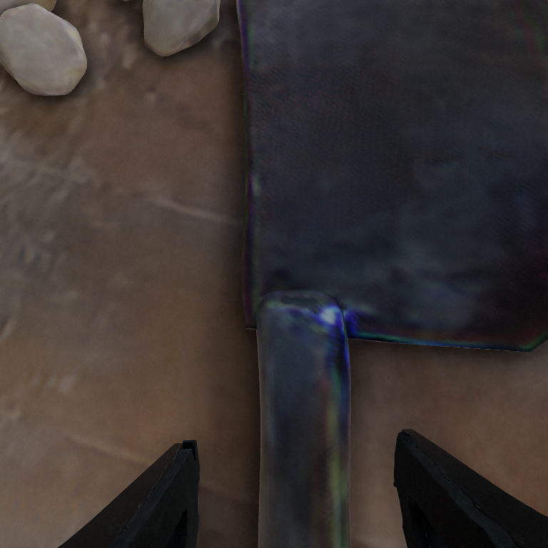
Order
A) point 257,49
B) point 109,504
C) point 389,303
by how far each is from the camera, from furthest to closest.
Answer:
1. point 257,49
2. point 389,303
3. point 109,504

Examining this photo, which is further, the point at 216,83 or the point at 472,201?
the point at 216,83

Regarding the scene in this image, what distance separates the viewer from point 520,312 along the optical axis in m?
0.107

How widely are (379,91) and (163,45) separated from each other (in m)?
0.079

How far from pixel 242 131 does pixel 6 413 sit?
120mm

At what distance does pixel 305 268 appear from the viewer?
0.372 feet

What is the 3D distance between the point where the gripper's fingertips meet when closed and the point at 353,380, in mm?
34

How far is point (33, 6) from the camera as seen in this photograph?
0.129 m

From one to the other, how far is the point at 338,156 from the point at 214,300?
0.199 feet

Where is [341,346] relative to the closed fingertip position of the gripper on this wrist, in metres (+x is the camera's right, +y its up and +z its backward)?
(0.013, 0.024, -0.013)

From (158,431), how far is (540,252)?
12.5 cm

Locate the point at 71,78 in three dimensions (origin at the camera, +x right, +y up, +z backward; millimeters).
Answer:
(-72, 70, -137)

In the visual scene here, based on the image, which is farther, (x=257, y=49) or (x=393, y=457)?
(x=257, y=49)

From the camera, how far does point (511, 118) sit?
0.123 meters

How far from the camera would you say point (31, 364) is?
0.405 feet

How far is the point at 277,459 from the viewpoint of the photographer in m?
0.094

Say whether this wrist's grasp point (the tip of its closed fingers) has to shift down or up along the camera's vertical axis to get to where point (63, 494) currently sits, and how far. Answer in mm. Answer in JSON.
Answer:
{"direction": "down", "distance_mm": 22}

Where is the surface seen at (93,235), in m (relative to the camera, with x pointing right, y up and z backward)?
(-0.062, 0.013, -0.131)

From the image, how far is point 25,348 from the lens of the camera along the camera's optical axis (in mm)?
125

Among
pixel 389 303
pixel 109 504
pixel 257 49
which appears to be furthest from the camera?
pixel 257 49

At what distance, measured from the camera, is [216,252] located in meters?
0.128

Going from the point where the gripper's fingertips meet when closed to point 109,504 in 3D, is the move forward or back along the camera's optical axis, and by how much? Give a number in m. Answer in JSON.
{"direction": "back", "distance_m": 0.027}

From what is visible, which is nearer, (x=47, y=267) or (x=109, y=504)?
(x=109, y=504)

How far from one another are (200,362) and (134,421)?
0.027 meters

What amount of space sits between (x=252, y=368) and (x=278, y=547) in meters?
0.046

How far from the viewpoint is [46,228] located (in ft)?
0.435

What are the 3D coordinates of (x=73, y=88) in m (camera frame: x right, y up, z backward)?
(-0.075, 0.069, -0.143)
